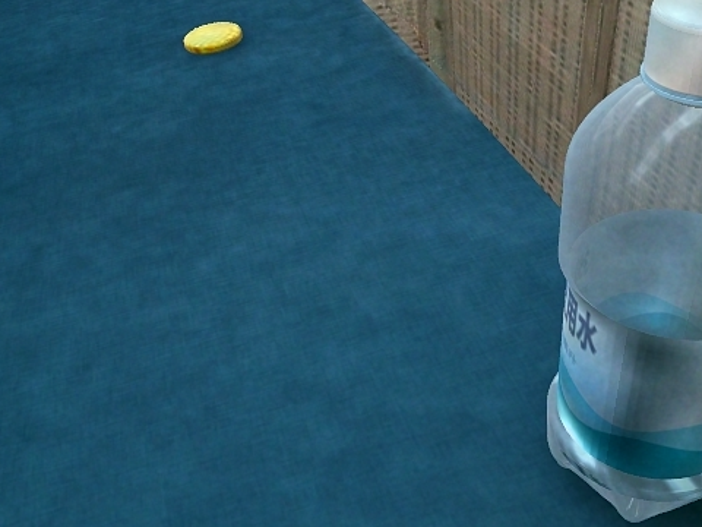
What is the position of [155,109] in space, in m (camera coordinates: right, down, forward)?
(-0.141, -0.111, 0.528)

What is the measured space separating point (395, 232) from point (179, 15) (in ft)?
1.304

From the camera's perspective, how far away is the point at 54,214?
43.7cm

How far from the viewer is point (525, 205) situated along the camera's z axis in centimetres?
38.7

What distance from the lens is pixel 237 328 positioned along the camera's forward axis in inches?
13.46

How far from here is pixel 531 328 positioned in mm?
320

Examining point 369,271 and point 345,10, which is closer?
point 369,271

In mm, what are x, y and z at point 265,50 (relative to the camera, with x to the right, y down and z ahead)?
(-68, -169, 583)

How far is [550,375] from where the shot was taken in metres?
0.299

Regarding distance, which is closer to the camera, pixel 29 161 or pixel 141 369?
pixel 141 369

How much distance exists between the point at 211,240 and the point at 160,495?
0.156 meters

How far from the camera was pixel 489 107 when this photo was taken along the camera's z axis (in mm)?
1316

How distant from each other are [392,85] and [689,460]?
0.348 meters

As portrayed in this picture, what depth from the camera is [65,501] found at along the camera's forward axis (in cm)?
28.0

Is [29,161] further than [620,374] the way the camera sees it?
Yes

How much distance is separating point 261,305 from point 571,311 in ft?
0.571

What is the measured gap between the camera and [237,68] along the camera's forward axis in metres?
0.564
